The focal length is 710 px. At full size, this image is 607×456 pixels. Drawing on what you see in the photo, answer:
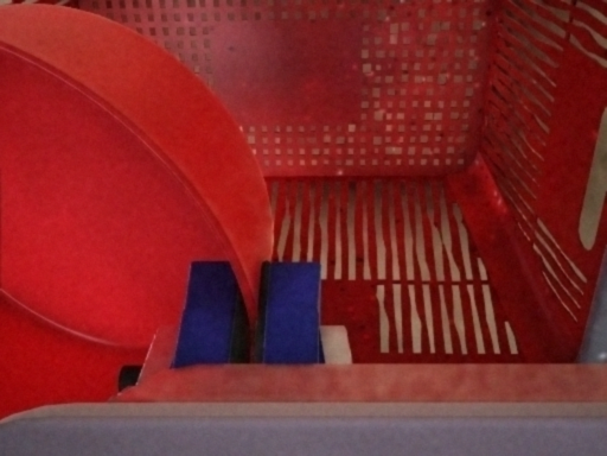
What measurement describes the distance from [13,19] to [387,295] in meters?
0.24

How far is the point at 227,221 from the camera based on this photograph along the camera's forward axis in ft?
0.42

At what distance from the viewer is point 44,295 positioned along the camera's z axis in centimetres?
20.2

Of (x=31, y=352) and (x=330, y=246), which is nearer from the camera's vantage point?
(x=31, y=352)

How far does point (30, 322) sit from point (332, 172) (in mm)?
233

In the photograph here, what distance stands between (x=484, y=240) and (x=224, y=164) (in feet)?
0.83

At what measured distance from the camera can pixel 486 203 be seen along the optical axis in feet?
1.25

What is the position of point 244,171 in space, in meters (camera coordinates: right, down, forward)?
(-0.012, -0.012, 0.149)

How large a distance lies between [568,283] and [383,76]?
0.15 meters

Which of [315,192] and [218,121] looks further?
[315,192]

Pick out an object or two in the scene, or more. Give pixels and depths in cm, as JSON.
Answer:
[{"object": "basket", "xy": [326, 92], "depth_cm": 38.4}]

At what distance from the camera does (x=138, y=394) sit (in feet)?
0.21

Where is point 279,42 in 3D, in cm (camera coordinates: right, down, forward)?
(-1.3, -9.6, 37.0)

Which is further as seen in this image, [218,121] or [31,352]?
[31,352]

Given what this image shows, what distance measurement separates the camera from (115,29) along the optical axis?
14.6 centimetres

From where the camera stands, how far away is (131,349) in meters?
0.20

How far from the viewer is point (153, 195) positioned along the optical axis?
0.573ft

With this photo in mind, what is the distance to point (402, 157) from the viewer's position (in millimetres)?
403
